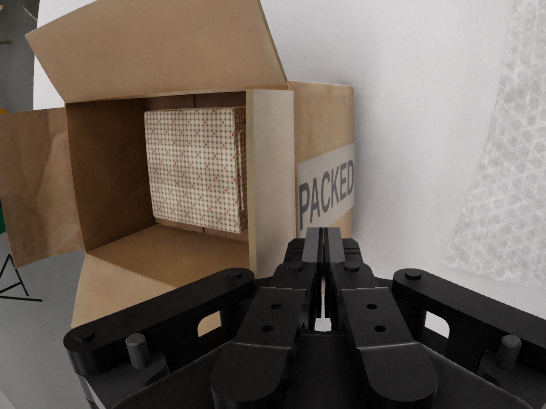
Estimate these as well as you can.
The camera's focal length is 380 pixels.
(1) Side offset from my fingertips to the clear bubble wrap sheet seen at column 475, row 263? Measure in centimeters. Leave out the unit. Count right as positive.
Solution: +11.1
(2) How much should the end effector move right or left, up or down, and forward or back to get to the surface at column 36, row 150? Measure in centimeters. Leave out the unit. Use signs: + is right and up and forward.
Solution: -24.0, +3.2, +10.9
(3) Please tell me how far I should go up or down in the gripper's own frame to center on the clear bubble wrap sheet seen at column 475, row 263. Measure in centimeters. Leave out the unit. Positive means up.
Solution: -5.1
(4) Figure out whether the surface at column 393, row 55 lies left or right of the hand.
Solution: right
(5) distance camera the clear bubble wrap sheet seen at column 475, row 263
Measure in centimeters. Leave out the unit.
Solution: 25.2
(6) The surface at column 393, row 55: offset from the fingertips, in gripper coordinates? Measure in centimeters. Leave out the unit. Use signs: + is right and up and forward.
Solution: +5.0, +9.4, +12.8
